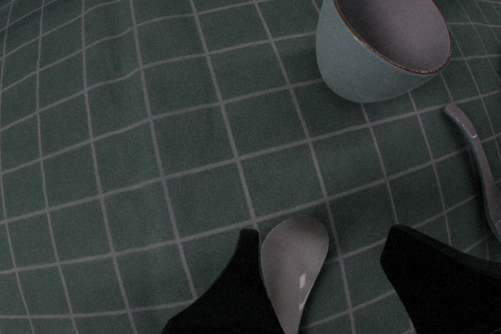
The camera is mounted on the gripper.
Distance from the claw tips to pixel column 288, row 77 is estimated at 11.4 cm.
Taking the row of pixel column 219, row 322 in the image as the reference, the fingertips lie above it.
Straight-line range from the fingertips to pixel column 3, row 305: 24.7 cm.
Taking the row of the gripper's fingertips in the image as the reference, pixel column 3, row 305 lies below it.
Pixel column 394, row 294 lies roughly 9.9 cm from the fingertips.
